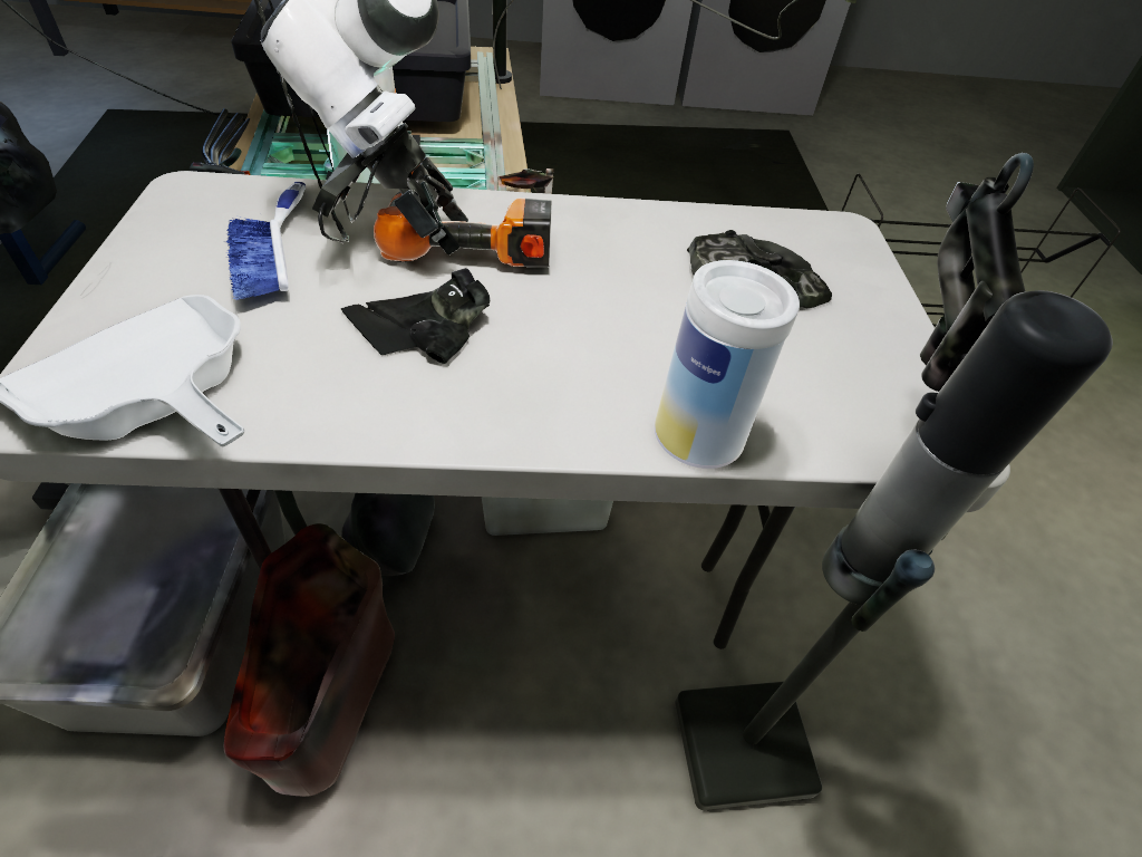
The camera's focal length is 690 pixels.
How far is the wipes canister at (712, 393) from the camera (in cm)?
74.6
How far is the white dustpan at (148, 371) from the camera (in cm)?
78.4
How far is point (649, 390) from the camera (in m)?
0.881
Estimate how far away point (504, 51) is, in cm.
174.3
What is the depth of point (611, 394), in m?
0.871
